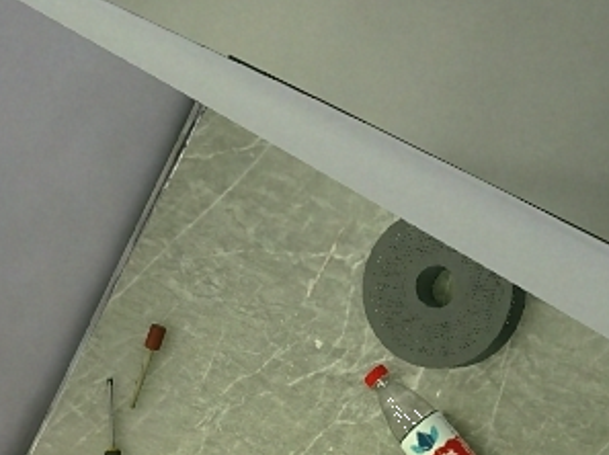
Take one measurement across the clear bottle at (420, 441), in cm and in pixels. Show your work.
Actual size ≈ 6.4 cm
Endpoints: (406, 454), (446, 420)
Size in the image = sqrt((446 - 406)^2 + (454 - 420)^2) = 52 px
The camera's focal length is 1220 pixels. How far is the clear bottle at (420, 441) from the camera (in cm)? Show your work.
Distance from the camera = focal length * actual size / size in the image = 1220 * 6.4 / 52 = 150.2 cm
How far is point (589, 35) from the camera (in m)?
2.397
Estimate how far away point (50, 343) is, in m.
1.738
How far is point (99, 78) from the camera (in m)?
1.592
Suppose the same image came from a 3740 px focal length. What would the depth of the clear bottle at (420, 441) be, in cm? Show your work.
Distance from the camera = focal length * actual size / size in the image = 3740 * 6.4 / 52 = 460.3 cm
